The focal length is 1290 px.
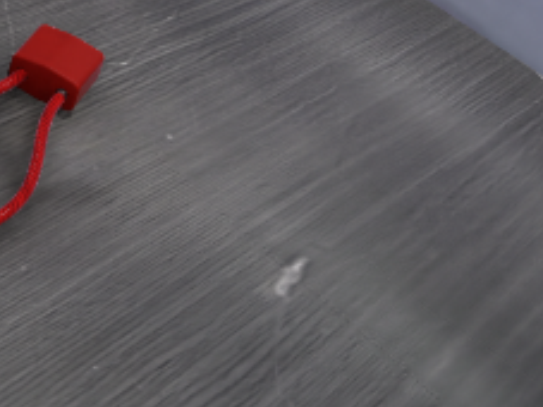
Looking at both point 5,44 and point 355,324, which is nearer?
point 355,324

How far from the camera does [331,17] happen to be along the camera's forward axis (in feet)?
2.365

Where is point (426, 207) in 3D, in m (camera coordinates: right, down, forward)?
(0.074, 0.002, 0.617)

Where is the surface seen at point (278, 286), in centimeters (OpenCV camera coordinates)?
(0.3, 3.4, 53.6)

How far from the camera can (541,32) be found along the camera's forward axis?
75.0 cm

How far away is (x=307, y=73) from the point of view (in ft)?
2.194

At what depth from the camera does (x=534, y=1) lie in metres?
0.747

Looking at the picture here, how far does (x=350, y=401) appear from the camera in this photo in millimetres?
501

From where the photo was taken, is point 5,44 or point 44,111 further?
point 5,44

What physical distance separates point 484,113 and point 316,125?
0.114 metres

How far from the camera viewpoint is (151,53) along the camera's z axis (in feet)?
2.070

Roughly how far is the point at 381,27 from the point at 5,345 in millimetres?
350

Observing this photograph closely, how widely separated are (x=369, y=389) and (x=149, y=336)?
9.1cm

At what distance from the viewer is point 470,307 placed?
1.873 feet

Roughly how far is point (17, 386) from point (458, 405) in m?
0.180

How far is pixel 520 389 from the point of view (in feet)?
1.779
